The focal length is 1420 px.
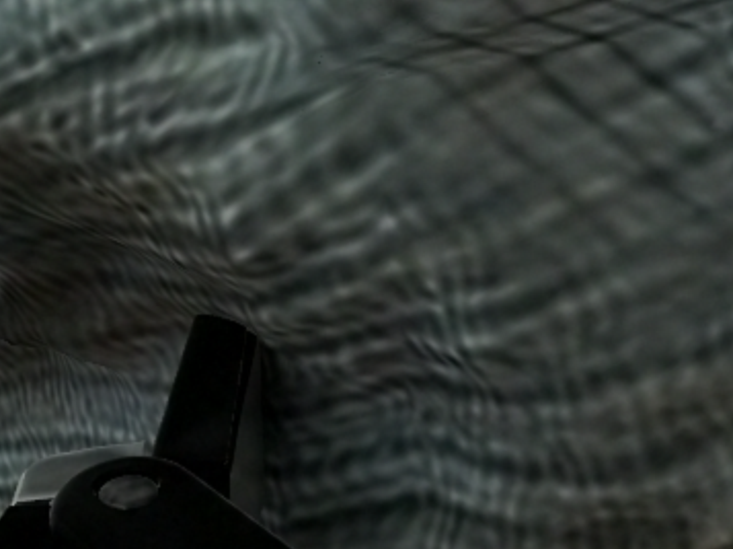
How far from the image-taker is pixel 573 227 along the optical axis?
13.5 cm

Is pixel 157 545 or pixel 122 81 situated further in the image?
pixel 122 81

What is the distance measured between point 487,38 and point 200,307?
41mm

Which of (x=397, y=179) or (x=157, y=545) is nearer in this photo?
(x=157, y=545)

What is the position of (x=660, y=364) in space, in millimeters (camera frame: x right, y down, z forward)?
(29, 9, 137)

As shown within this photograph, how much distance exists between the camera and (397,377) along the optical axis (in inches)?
5.71

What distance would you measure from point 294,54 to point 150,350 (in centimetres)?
4.9

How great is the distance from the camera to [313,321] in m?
0.137

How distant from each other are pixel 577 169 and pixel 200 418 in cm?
4.3

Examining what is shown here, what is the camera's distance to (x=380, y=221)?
12.9 cm

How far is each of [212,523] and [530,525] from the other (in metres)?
0.044

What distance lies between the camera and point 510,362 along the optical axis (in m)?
0.135

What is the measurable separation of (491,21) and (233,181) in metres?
0.030

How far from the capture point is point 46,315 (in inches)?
6.28

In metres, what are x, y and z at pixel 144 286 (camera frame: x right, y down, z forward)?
(-0.023, 0.001, 0.151)

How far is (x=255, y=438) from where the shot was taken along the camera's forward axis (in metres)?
0.147

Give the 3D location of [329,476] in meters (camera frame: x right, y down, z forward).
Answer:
(-0.004, 0.022, 0.153)

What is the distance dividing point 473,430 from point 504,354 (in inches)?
0.47

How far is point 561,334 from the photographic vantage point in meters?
0.135

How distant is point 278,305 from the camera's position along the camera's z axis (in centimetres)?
13.7

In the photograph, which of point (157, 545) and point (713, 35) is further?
point (713, 35)
